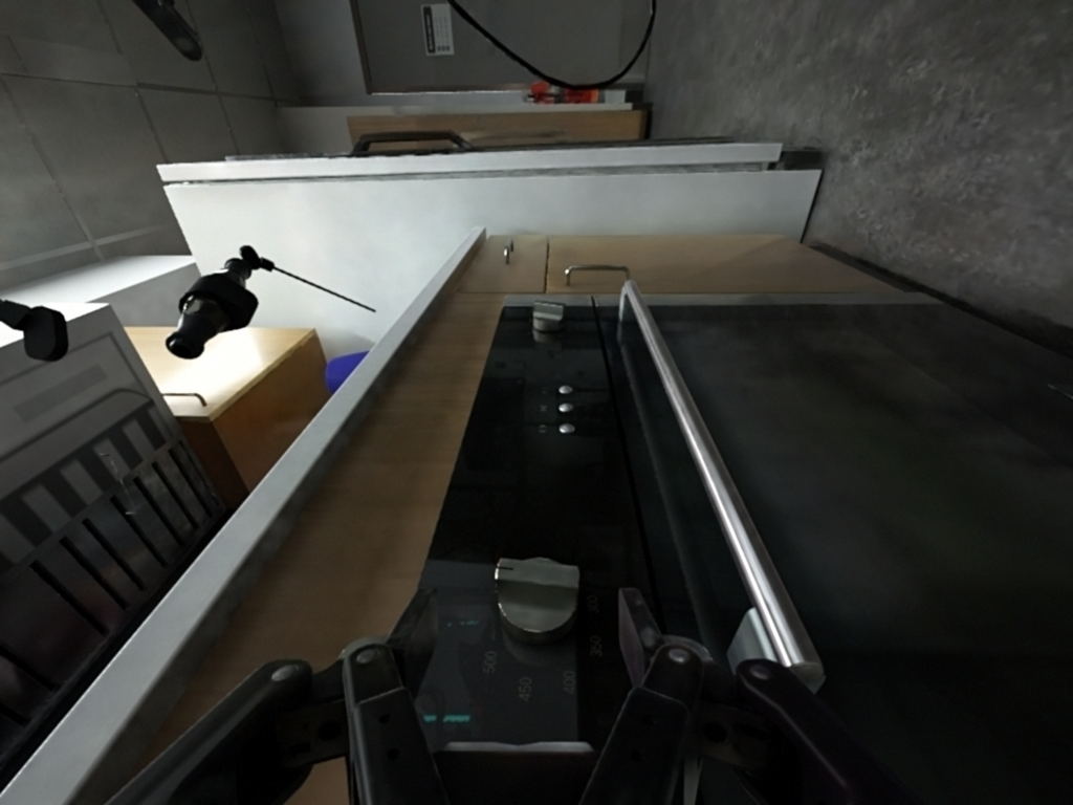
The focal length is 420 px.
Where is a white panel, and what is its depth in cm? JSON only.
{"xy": [663, 164], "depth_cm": 105.0}
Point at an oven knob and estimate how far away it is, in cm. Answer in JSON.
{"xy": [529, 599], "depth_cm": 19.5}
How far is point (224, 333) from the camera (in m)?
1.21
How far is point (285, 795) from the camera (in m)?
0.10
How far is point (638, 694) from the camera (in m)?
0.09
